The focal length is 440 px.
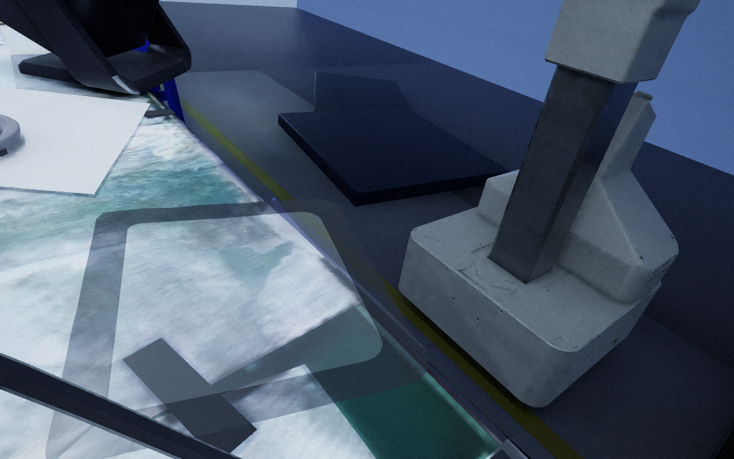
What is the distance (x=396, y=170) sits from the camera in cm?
193.7

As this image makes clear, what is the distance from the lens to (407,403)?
209 millimetres

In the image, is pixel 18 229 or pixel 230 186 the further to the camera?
pixel 230 186

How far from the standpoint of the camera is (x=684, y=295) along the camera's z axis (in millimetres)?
1541

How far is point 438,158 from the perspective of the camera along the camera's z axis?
2108mm

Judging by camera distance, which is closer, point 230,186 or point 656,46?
point 230,186

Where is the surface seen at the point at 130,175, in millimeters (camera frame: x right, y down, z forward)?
(-187, -43, 348)

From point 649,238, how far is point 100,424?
3.955 ft

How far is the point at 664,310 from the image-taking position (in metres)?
1.450

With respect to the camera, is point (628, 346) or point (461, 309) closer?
point (461, 309)

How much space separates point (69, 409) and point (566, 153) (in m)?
0.959

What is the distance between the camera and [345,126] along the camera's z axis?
7.545 ft

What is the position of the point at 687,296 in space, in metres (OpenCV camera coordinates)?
(1.120, 0.235, 1.536)

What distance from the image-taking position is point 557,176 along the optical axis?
0.928 m

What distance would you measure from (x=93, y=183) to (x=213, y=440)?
0.235m

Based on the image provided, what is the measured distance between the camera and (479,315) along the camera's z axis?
1032 millimetres

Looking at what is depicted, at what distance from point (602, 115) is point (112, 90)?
81.7 centimetres

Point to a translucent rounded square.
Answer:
(330, 332)
